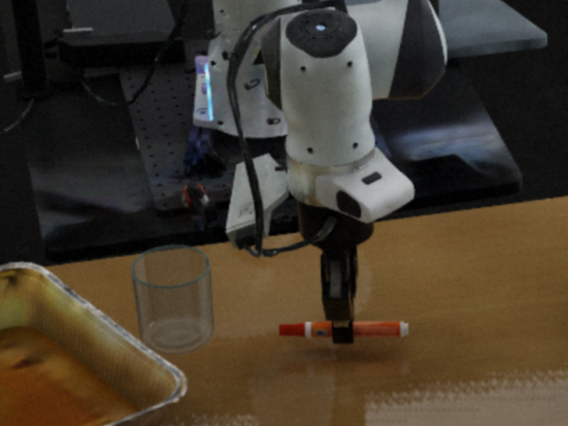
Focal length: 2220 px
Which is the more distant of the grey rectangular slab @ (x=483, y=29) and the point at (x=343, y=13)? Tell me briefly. The grey rectangular slab @ (x=483, y=29).
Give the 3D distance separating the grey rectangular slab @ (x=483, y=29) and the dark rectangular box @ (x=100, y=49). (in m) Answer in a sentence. It comes to 0.52 metres.
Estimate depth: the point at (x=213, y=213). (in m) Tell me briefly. Maybe 2.64 metres.
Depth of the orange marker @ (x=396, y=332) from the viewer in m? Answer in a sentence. That's 2.28 metres.
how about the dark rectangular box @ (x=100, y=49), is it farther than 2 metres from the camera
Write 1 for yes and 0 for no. 1
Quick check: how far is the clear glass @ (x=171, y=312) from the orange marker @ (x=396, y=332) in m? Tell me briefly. Estimated: 0.23 metres.
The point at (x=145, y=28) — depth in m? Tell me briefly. 3.16 metres.
